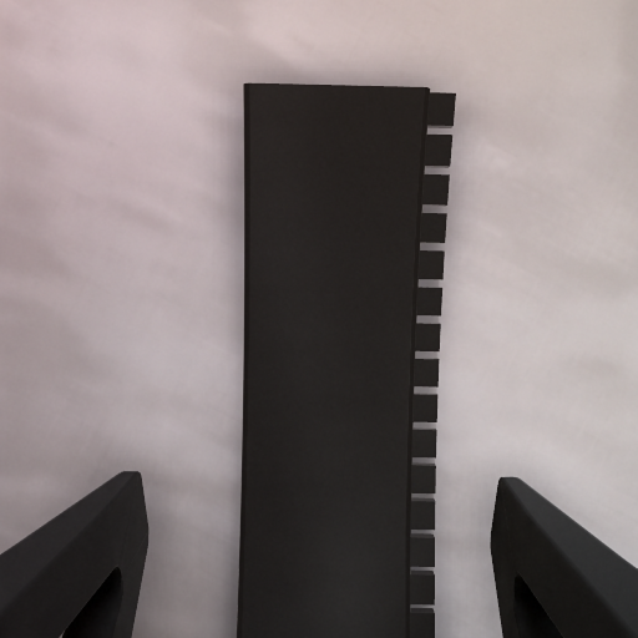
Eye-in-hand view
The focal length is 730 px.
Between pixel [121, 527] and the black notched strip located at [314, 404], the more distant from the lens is the black notched strip located at [314, 404].
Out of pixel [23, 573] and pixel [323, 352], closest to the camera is pixel [23, 573].
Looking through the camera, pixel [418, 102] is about 11.5 centimeters away.
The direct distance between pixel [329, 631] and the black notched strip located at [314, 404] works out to 3.8 centimeters.
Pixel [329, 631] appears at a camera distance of 12.3 centimeters.
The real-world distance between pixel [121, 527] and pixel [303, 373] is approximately 3.9 centimeters.
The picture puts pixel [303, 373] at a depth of 12.5 centimeters.
